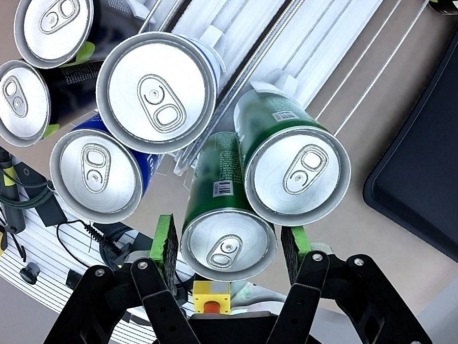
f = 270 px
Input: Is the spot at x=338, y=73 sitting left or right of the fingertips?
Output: Right.
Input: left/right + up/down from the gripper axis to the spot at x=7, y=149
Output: 0.275 m to the left and 0.013 m up.
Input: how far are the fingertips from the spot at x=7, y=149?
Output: 0.301 m.
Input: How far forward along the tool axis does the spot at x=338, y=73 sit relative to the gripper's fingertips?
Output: 0.119 m.
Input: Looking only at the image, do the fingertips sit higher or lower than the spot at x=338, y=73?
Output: Lower.
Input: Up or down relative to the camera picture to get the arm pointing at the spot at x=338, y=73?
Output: Up.
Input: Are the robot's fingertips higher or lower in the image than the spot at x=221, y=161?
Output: Lower.
